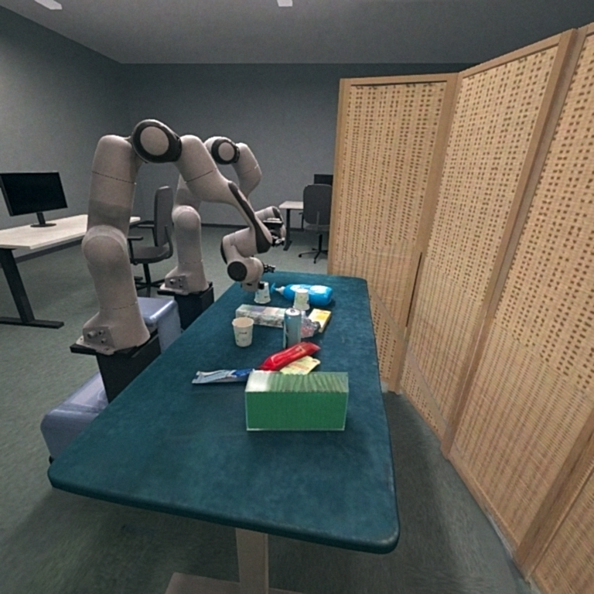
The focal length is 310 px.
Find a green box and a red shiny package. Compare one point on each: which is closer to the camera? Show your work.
Green box: pixel (300, 394), depth ≈ 69.0 cm
Red shiny package: pixel (311, 348), depth ≈ 100.9 cm
Compare the depths: 69.0 < 100.9
Closer: green box
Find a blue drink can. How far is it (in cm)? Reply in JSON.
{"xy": [289, 324], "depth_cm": 99.1}
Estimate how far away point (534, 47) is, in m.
0.99
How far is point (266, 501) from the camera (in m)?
0.58
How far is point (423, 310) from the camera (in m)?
1.66
